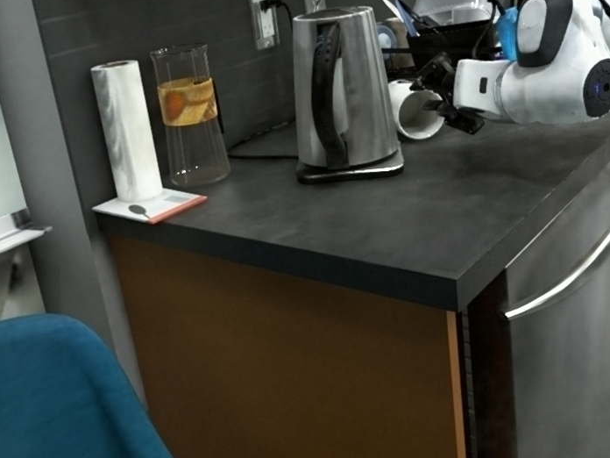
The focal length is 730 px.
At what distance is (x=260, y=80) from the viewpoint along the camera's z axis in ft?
4.525

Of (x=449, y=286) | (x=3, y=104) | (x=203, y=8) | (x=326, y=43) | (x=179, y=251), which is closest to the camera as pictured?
(x=449, y=286)

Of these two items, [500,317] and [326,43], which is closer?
[500,317]

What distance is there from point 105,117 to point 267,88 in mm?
420

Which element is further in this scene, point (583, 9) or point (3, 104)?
point (3, 104)

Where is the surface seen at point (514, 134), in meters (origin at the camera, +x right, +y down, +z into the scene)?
(0.341, -0.154, 1.187)

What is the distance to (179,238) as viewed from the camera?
1.015 meters

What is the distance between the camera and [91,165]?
1.104 metres

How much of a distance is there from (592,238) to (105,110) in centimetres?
74.1

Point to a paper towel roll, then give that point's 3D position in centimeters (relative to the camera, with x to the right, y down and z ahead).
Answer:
(139, 184), at (-24.8, -6.7, 109.1)

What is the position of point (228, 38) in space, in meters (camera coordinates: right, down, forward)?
(-0.139, -0.344, 1.294)

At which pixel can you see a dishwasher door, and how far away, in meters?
(578, 367), 1.111 meters

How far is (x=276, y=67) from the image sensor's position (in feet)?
4.626

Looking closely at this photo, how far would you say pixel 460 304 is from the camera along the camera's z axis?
2.533 feet

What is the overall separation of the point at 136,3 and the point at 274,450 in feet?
2.332

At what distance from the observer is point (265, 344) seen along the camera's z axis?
1011 mm

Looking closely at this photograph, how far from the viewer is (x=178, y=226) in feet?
3.303

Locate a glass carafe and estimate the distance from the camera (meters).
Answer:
(190,127), 1.116 meters

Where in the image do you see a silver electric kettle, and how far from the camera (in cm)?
(366, 135), 106.0 cm

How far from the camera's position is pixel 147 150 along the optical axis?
108.6 cm

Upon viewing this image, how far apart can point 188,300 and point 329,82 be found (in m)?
0.381
